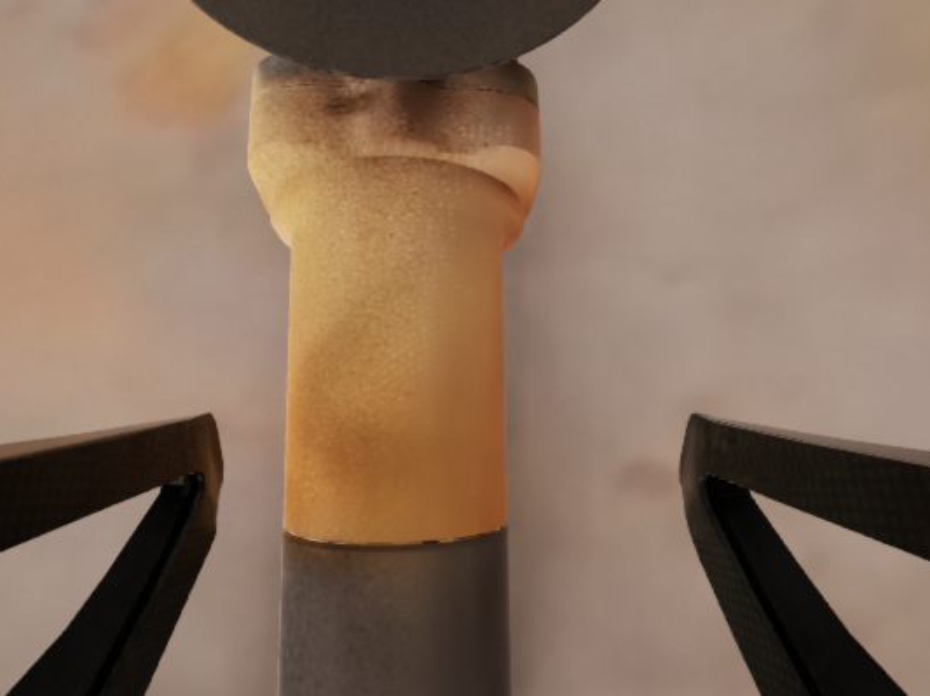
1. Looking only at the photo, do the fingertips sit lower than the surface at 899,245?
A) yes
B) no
A)
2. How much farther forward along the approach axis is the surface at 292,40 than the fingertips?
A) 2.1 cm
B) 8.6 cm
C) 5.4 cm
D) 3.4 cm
A)
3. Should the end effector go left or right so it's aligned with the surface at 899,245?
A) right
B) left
A)
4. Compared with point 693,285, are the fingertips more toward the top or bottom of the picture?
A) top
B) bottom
B)
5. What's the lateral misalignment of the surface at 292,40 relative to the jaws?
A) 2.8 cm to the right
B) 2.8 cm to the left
B)
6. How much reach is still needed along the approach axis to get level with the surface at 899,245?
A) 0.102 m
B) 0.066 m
A)
